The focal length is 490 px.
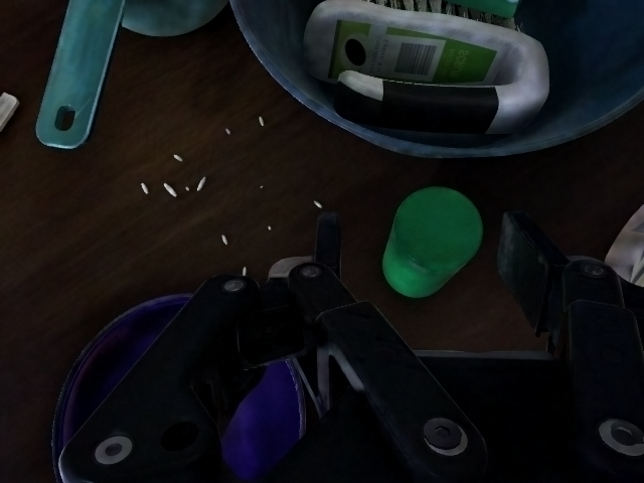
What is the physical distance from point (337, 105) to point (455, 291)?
0.308ft

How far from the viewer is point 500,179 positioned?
0.747ft

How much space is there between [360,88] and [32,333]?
0.581ft

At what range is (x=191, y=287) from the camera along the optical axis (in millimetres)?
222

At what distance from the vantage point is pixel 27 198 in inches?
9.33

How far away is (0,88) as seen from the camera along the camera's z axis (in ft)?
0.834

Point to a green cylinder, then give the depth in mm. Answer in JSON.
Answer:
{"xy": [426, 247], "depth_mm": 161}

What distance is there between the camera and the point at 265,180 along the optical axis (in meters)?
0.233

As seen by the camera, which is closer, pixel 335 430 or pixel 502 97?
pixel 335 430

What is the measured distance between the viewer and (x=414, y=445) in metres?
0.070

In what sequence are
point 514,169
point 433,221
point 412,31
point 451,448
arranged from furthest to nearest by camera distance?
point 514,169 → point 412,31 → point 433,221 → point 451,448

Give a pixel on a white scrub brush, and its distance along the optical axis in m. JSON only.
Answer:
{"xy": [495, 66], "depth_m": 0.219}

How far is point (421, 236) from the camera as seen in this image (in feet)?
0.532

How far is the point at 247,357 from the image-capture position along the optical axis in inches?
4.62

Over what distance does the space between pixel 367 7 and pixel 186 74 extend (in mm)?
101

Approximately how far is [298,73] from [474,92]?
7.3 cm

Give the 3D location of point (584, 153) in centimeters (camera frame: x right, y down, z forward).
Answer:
(12.1, -4.1, 22.9)

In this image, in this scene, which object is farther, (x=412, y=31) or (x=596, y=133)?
(x=596, y=133)

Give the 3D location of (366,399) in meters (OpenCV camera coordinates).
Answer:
(0.007, 0.026, 0.081)
